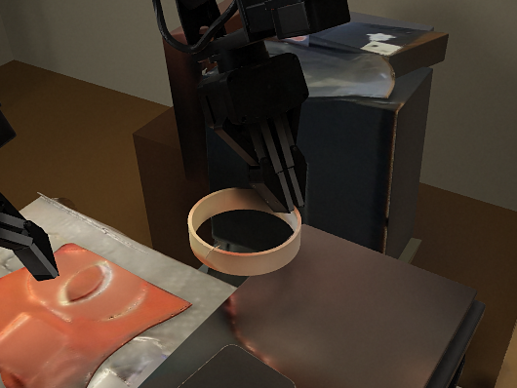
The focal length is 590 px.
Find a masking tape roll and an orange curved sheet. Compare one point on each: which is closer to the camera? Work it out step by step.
Masking tape roll: at (285, 252), depth ≈ 50.2 cm
Orange curved sheet: at (93, 298), depth ≈ 73.1 cm
Depths: 50.2 < 73.1
Closer to the camera: masking tape roll
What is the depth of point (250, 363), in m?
0.472
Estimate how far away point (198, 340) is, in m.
0.503
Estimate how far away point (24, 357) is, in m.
0.664
